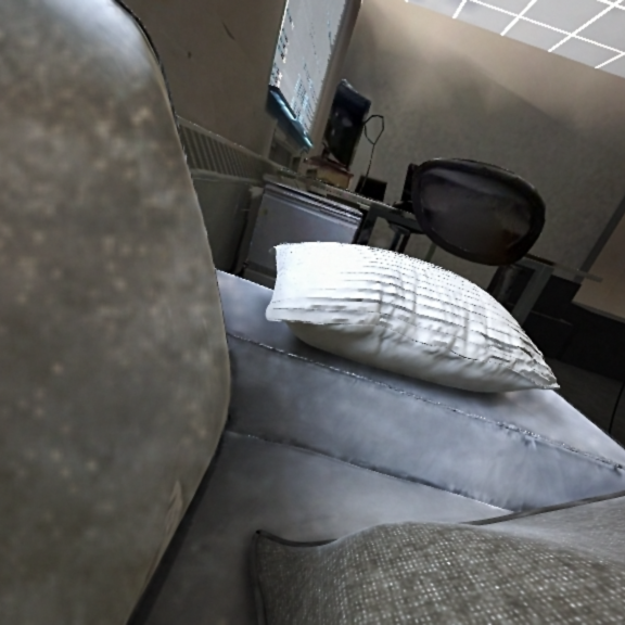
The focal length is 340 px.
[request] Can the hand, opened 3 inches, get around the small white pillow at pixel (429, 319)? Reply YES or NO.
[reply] NO
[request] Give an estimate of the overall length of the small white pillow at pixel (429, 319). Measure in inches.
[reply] 14.9 inches
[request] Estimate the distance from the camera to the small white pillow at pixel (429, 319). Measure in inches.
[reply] 16.9 inches
